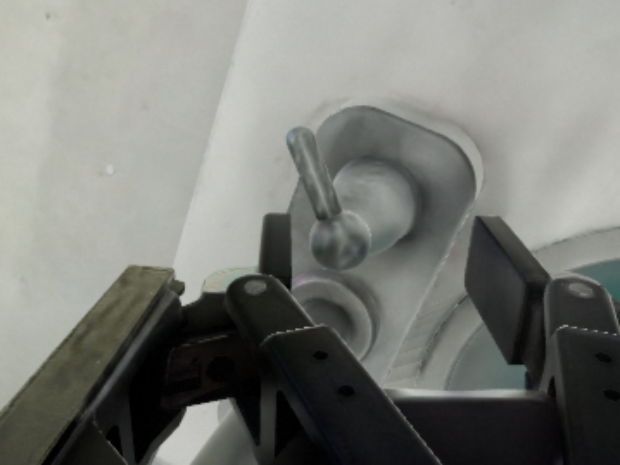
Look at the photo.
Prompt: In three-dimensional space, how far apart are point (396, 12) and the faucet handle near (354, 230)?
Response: 8.3 cm

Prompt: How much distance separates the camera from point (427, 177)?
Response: 20.6 cm

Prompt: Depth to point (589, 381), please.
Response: 9.5 cm

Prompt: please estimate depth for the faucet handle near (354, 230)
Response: 16.8 cm

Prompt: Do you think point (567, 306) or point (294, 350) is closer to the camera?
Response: point (294, 350)

